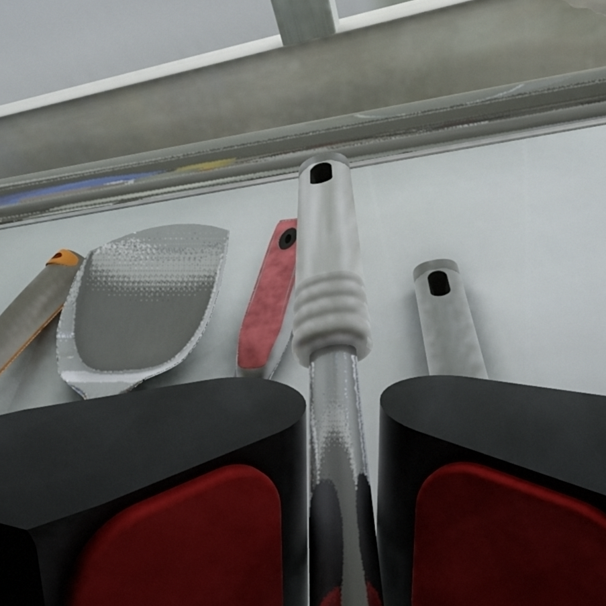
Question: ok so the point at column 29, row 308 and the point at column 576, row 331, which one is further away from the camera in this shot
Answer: the point at column 29, row 308

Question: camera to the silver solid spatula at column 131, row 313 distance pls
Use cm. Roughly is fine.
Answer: 28cm

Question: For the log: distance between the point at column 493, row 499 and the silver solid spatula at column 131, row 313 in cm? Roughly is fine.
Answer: 24cm

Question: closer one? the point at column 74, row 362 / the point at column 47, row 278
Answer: the point at column 74, row 362

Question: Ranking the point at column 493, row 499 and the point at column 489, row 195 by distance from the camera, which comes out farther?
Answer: the point at column 489, row 195

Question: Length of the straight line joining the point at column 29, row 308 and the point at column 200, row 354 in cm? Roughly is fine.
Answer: 11cm

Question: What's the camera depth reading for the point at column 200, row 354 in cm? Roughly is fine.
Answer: 26cm

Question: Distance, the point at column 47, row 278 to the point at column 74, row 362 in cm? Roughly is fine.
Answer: 7cm

